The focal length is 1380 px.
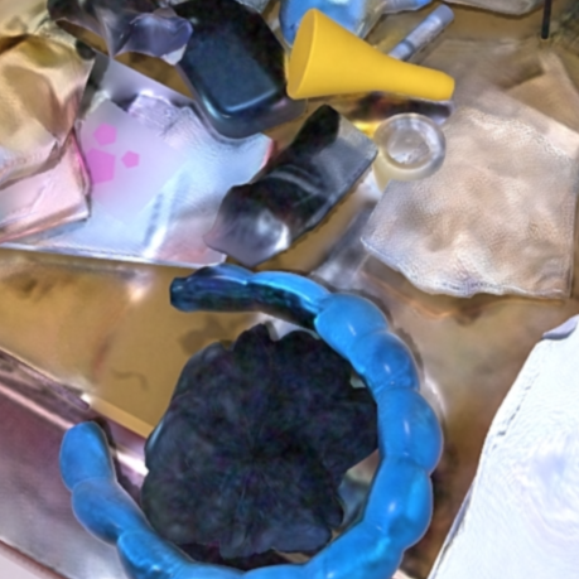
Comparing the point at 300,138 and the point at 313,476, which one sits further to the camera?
the point at 300,138

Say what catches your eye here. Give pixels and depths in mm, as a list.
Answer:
- yellow plastic cone (331, 53): 690 mm
- beige translucent bag (488, 199): 696 mm
- black scrunchie (297, 432): 640 mm

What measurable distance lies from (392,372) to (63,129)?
0.738 ft

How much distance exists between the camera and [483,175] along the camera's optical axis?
2.295ft

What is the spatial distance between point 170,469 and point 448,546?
0.743 feet

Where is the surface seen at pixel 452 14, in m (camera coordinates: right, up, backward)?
(0.089, 0.150, -0.751)

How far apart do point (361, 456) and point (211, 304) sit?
0.340 ft

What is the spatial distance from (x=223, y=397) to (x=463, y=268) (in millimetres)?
139

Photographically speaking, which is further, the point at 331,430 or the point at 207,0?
the point at 207,0

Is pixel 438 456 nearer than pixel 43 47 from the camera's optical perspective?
Yes

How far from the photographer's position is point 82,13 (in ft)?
2.29

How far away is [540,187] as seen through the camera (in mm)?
711

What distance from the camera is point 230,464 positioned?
623 mm

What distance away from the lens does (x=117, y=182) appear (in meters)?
0.72

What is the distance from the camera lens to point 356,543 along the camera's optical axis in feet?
1.93

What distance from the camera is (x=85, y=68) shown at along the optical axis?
71.3cm

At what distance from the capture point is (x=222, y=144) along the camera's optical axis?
729mm

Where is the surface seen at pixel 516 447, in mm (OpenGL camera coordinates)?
(68, -47, -417)
